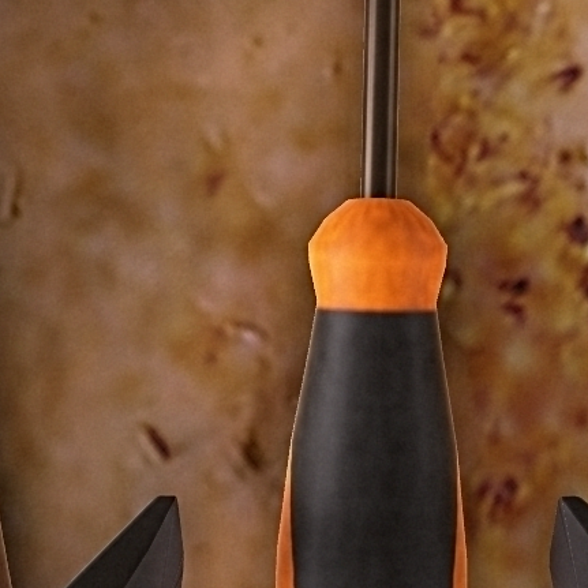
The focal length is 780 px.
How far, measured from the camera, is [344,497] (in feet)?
0.365

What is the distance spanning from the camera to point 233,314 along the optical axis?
0.138 metres

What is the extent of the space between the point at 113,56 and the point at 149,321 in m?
0.047

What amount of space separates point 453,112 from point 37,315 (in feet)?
0.267

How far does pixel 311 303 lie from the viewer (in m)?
0.137

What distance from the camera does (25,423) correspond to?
14.2cm

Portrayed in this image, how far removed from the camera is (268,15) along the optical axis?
0.438ft

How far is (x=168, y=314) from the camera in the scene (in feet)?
0.455

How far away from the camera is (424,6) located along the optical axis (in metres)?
0.131

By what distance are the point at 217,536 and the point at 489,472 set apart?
0.162ft

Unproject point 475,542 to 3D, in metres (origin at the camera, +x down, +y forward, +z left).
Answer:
(0.044, 0.138, -0.032)

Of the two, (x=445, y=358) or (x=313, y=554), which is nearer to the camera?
(x=313, y=554)

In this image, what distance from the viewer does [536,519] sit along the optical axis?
0.137m

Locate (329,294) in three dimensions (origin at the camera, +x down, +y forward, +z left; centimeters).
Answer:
(0.0, 11.7, -0.5)

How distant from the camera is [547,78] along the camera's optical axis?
13.1 centimetres

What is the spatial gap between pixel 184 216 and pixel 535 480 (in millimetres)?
77

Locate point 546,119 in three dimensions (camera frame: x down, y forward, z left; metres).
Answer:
(-0.030, 0.132, -0.044)

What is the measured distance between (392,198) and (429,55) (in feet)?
0.099

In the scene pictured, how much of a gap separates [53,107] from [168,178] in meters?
0.024

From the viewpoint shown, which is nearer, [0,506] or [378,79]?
[378,79]
